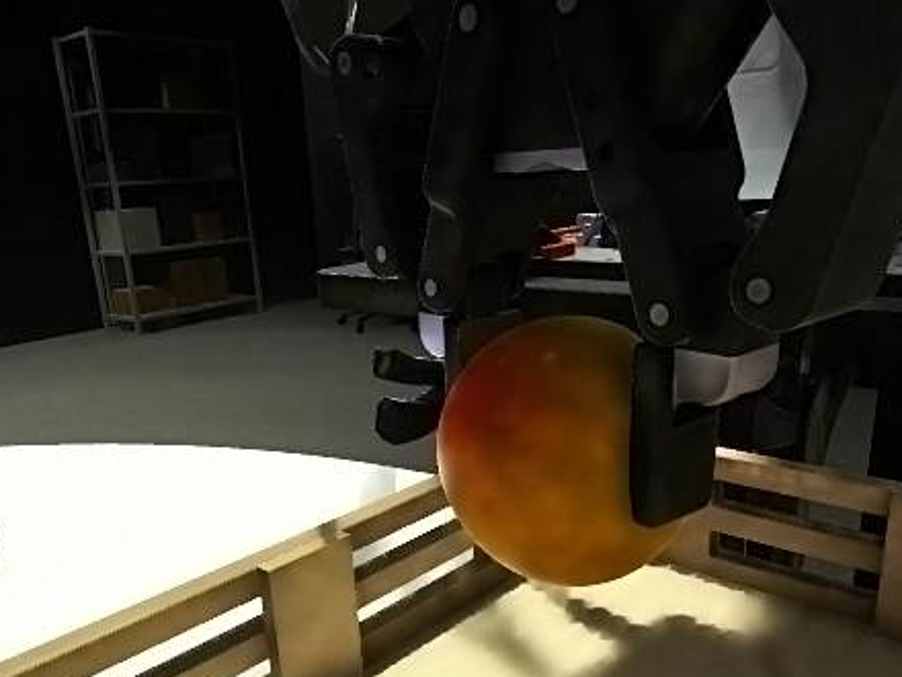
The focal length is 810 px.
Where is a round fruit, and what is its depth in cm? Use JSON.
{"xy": [564, 417], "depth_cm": 15.6}
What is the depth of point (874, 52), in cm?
10.9
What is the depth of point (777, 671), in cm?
24.5
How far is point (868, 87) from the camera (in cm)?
11.0
